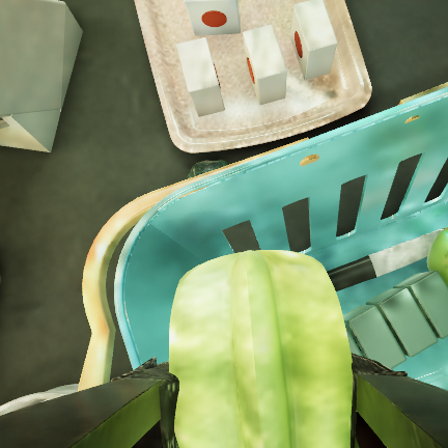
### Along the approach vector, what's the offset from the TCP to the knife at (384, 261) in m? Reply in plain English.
For the fingertips to be even with the knife at (384, 261), the arm must advance 0.160 meters.

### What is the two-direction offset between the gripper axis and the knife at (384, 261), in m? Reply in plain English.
The in-plane displacement from the gripper axis to the knife at (384, 261) amounts to 0.076 meters to the right and 0.025 meters down.

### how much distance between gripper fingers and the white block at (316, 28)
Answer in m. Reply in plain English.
The separation between the fingertips and the white block at (316, 28) measures 0.233 meters.

